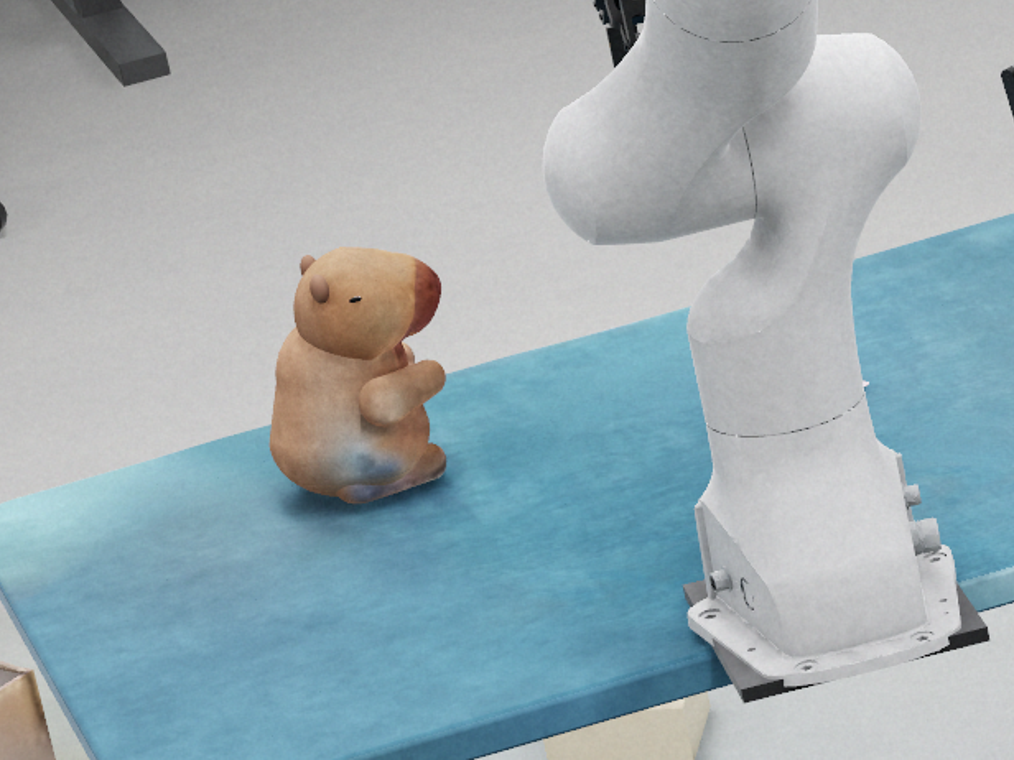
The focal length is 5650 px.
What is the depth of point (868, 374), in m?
4.283
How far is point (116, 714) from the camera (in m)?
3.928
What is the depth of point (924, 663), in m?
5.566
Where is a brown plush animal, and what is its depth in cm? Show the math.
Location: (361, 387)
Opposite edges: (358, 246), (358, 502)
Size in the image = 502 - 246 = 256 px
Actual size ≈ 19.1 cm
Distance from the camera = focal length * actual size / size in the image = 5650 * 19.1 / 256 = 421.5 cm
